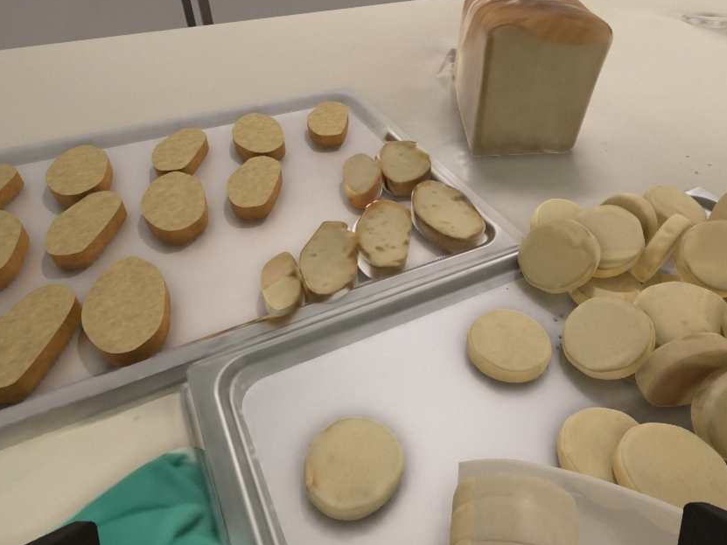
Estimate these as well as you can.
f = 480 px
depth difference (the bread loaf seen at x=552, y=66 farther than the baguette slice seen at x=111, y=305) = 0.12 m
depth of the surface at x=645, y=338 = 0.27 m
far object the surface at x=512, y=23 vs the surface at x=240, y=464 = The surface at x=512, y=23
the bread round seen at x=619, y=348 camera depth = 0.28 m
